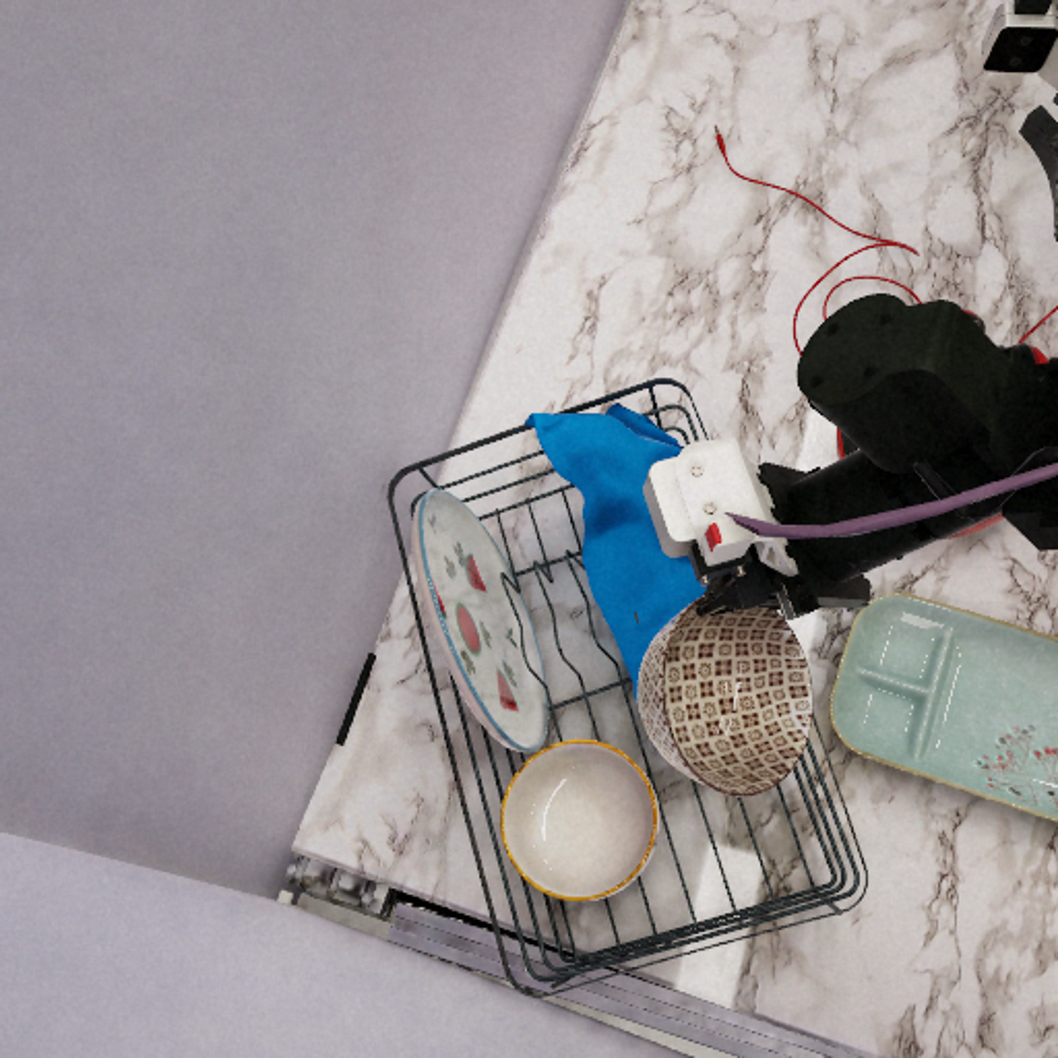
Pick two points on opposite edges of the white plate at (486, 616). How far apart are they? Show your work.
Physical size ≈ 20.4 cm
Edges: (435, 489), (522, 752)
Size in the image = sqrt((522 - 435)^2 + (752 - 489)^2) = 277 px
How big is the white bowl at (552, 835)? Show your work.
Physical size ≈ 11.4 cm
Edges: (579, 739), (579, 900)
Size in the image = 900 - 739 = 161 px
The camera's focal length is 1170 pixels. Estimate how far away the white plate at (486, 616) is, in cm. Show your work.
Depth = focal length * physical size / size in the image = 1170 * 20.4 / 277 = 86.2 cm
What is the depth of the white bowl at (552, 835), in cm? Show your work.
Depth = focal length * physical size / size in the image = 1170 * 11.4 / 161 = 82.8 cm
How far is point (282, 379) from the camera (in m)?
0.749
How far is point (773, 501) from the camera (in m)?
0.585
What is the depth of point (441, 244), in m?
0.941
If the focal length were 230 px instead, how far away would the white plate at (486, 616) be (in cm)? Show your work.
Depth = focal length * physical size / size in the image = 230 * 20.4 / 277 = 16.9 cm
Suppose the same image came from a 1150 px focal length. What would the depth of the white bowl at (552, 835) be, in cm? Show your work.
Depth = focal length * physical size / size in the image = 1150 * 11.4 / 161 = 81.4 cm
